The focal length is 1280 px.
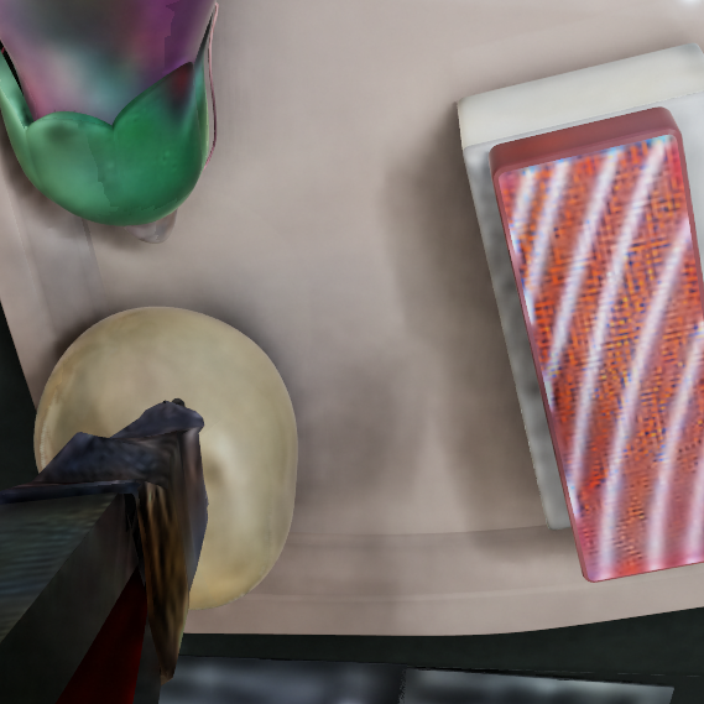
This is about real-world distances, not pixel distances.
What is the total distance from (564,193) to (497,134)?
14mm

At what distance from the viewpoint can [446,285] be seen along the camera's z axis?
21.3 cm

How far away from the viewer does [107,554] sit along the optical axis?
0.373 ft

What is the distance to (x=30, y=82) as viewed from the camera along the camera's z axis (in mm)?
172

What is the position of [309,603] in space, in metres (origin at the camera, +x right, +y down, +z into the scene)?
(-0.008, 0.047, 0.240)

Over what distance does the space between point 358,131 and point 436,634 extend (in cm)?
10.0

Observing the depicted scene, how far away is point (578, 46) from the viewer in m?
0.191

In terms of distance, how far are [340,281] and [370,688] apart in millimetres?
98

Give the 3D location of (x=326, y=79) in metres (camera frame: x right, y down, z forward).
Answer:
(-0.004, -0.041, 0.195)

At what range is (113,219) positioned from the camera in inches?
7.13

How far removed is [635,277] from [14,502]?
0.095m

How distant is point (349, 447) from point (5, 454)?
0.209ft

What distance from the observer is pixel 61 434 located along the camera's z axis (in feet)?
0.618

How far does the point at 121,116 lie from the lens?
17.1 cm

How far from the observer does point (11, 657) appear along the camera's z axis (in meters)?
0.089

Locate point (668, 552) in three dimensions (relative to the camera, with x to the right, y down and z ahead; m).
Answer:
(0.051, 0.032, 0.204)

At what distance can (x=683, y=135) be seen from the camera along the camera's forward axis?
0.175 m
